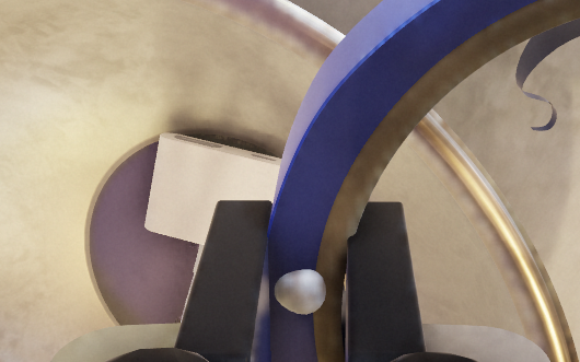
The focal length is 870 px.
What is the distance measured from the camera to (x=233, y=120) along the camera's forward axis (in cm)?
23.4

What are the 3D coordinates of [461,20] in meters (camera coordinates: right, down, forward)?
(0.018, -0.017, 0.092)

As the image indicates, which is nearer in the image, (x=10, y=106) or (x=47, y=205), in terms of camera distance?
(x=10, y=106)

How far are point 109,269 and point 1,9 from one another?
0.10 m

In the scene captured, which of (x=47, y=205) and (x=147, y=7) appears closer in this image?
(x=147, y=7)

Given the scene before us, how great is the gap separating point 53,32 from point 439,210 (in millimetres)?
101

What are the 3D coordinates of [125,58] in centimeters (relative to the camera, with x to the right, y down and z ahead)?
(-4.2, -3.1, 22.2)

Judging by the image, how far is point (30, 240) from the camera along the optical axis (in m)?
0.26

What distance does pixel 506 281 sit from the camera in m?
0.15

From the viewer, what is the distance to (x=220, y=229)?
10.3 cm

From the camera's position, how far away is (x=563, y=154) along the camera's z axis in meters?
0.22

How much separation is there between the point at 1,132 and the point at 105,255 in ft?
0.16

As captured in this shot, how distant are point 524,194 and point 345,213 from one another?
0.439ft

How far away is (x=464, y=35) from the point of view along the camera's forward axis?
9.3 cm

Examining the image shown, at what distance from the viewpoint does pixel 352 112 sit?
96 mm

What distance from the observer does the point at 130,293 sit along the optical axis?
26.5 centimetres

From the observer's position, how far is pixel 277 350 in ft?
0.35

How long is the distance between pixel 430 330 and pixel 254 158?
145 millimetres

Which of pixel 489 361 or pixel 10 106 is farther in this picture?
pixel 10 106

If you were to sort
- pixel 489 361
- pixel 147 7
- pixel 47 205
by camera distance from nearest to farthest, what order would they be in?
1. pixel 489 361
2. pixel 147 7
3. pixel 47 205

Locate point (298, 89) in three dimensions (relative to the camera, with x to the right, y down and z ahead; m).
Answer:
(0.002, -0.023, 0.213)

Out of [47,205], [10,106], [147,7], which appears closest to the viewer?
[147,7]
